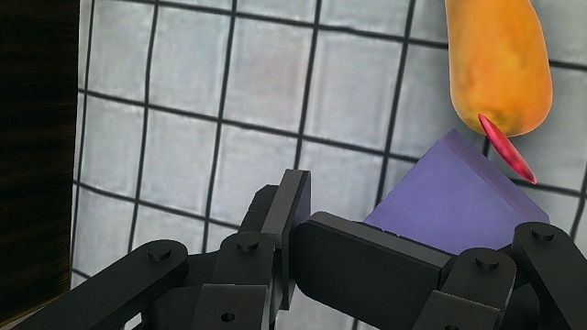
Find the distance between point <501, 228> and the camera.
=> Approximately 196 mm.
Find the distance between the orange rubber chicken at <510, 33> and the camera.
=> Approximately 189 mm.
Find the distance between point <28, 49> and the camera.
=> Approximately 577 mm.
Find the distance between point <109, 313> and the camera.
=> Approximately 115 mm.
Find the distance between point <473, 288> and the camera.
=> Approximately 122 mm.
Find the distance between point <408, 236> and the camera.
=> Approximately 206 mm.
